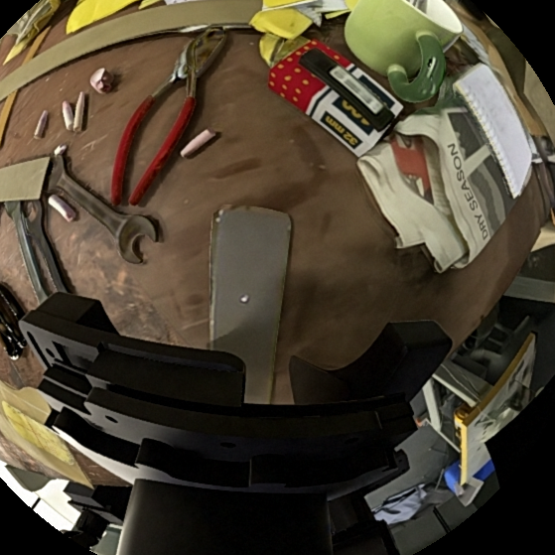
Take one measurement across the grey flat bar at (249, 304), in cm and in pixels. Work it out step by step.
Actual span ≈ 5.0 cm
Endpoints: (209, 300), (280, 308)
Span in the image = sqrt((280 - 209)^2 + (308 - 300)^2) = 71 px
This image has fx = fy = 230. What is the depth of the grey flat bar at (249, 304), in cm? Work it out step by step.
Depth = focal length * actual span / span in the image = 230 * 5.0 / 71 = 16.2 cm
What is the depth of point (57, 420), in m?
0.025
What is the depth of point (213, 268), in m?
0.155
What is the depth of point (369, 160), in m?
0.149
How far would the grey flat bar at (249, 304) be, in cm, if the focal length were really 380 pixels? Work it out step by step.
Depth = focal length * actual span / span in the image = 380 * 5.0 / 71 = 26.8 cm
